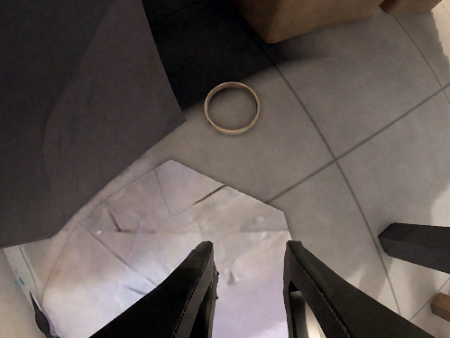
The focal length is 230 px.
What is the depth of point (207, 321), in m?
0.063
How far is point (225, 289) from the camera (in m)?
0.352
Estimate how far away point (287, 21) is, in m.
0.295
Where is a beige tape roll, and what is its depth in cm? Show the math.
Location: (247, 89)
Endpoints: (204, 107), (259, 107)
Size in pixels = 259 - 204 = 55 px
Real size ≈ 8.6 cm
Distance from the camera = focal length × real size / size in pixels = 230 × 8.6 / 55 = 36.0 cm
